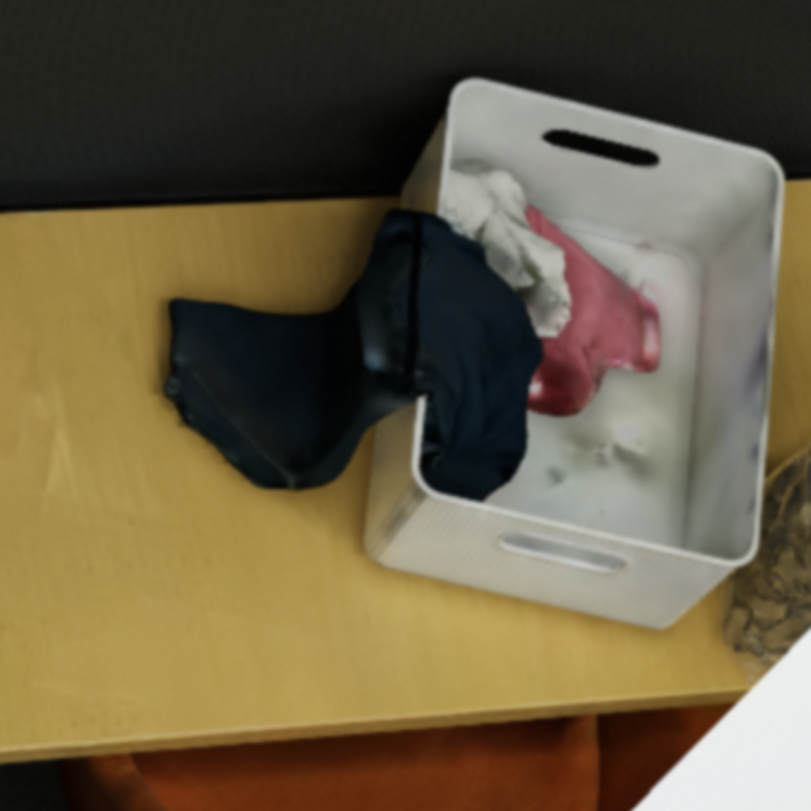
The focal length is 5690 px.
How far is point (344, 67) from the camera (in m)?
4.548
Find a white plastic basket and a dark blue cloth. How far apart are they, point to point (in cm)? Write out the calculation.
White plastic basket: at (657, 452), depth ≈ 465.4 cm
Dark blue cloth: at (395, 316), depth ≈ 442.4 cm
Gap in the image plane ≈ 23.2 cm
Depth gap = 465.4 - 442.4 = 23.0 cm
Total distance = sqrt(gap in the image plane^2 + depth gap^2) = sqrt(23.2^2 + 23.0^2) = 32.7 cm
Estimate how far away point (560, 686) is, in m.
4.530
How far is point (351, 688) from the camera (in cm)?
446.2
